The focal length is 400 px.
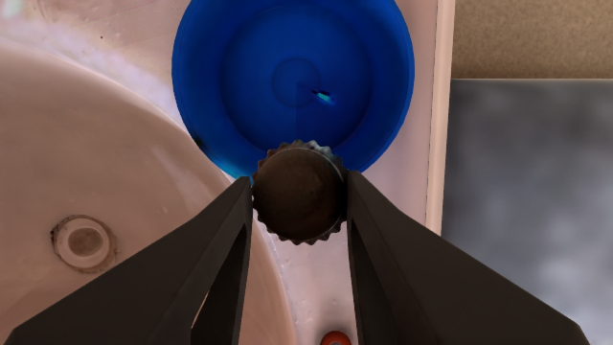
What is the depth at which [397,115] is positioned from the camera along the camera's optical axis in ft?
0.537

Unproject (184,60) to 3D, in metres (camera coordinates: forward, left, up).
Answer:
(0.162, 0.049, 0.045)

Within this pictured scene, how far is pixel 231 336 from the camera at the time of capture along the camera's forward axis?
101 millimetres

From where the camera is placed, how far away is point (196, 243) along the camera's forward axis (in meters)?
0.077

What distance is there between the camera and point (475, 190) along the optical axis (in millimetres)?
248

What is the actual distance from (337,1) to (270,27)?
0.040 meters

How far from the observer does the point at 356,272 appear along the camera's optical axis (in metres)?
0.106

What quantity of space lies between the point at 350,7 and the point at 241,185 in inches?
4.61

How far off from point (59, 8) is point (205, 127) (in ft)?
0.375

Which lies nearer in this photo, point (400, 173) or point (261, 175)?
point (261, 175)

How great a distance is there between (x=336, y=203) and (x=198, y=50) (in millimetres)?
102

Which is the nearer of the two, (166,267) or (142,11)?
(166,267)

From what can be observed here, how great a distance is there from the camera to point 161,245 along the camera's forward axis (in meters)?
0.076

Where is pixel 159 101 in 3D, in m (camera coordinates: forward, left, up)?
(0.221, 0.081, 0.039)

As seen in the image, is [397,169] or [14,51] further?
[14,51]

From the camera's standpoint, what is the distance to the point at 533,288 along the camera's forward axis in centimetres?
24.8

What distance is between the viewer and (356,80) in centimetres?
21.5

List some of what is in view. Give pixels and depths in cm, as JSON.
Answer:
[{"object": "round sink drain", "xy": [83, 234], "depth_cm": 49.6}, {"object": "round dark cap", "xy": [294, 192], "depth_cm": 11.9}]
